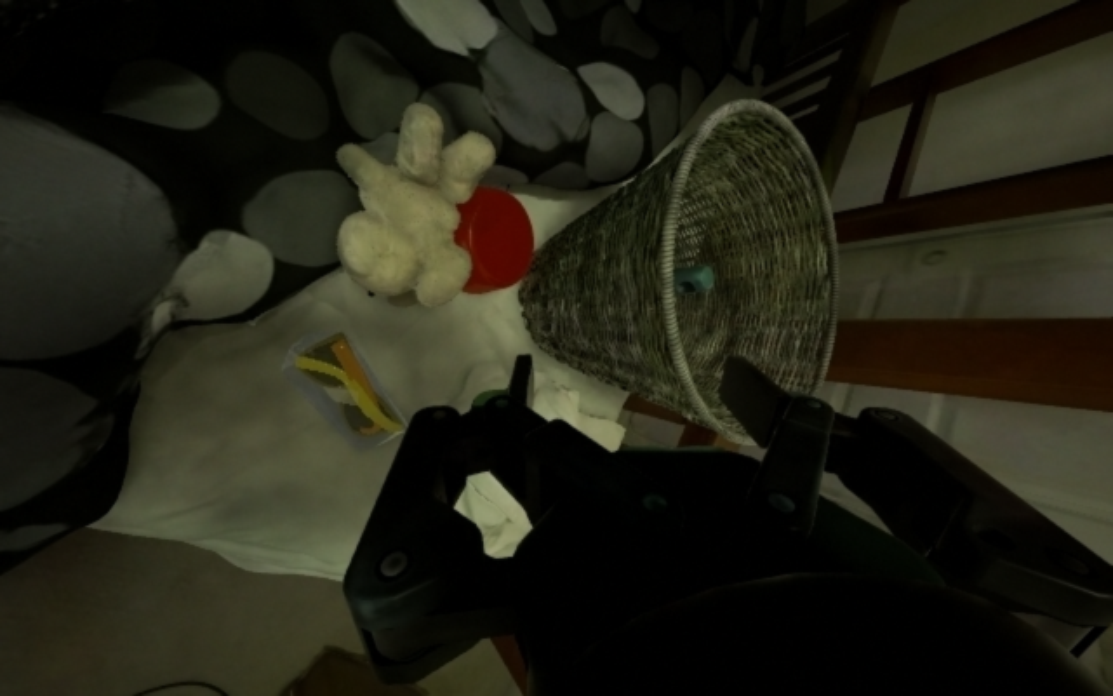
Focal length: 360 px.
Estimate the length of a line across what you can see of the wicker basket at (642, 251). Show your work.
Actual size ~ 29.1 cm
Edge pixels: (601, 380), (829, 204)
Size in pixels = sqrt((829 - 601)**2 + (380 - 204)**2) = 288 px
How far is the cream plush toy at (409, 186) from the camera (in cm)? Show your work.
Actual size ~ 15.9 cm
Edge pixels: (386, 295), (427, 104)
Size in pixels = sqrt((427 - 386)**2 + (295 - 104)**2) = 195 px
Distance = focal length * actual size / size in pixels = 360 * 15.9 / 195 = 29.4 cm
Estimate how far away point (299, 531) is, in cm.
37.8
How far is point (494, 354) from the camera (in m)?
0.464
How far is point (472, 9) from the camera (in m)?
0.321
